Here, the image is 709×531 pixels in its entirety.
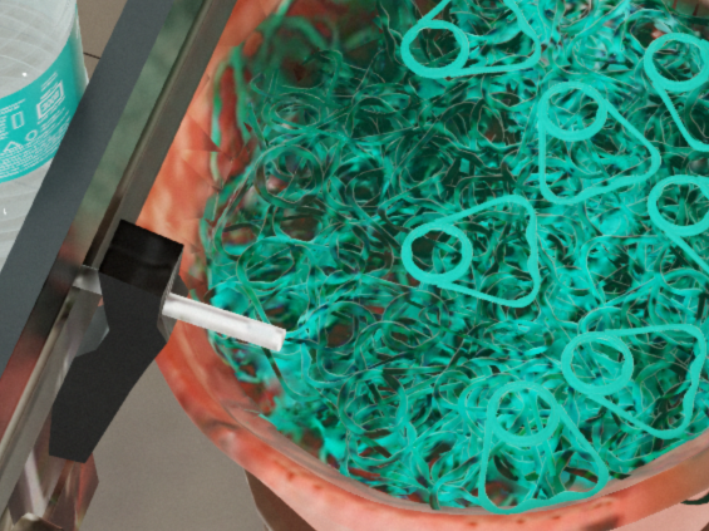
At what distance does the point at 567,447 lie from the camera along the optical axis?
152.3cm

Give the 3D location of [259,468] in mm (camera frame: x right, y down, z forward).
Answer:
(-43, 91, 1480)

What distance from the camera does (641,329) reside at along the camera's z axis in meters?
1.504

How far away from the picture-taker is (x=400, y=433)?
154.9 centimetres

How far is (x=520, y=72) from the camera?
161.0 centimetres

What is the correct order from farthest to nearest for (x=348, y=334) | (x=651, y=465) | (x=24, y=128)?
(x=348, y=334) → (x=651, y=465) → (x=24, y=128)

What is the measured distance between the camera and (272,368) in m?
1.559

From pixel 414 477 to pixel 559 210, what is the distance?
15.7 centimetres

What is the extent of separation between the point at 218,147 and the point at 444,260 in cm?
13.8

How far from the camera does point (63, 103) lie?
4.574ft

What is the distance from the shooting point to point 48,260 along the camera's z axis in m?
1.378

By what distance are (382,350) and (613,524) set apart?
6.97 inches

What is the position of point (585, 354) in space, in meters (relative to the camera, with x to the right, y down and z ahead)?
(0.108, 0.042, 1.546)

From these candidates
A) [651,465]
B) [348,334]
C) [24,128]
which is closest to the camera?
[24,128]

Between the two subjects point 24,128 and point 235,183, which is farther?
point 235,183

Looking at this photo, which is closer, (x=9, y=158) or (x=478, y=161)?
(x=9, y=158)

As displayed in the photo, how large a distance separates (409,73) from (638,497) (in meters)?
0.286

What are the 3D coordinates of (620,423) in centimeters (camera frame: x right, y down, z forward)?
(12.0, 7.1, 149.2)

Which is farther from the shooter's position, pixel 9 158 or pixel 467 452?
pixel 467 452

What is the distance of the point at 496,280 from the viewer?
156.6 centimetres

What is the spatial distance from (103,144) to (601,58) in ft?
0.979

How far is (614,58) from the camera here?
1593 millimetres

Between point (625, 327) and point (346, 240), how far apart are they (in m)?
0.162
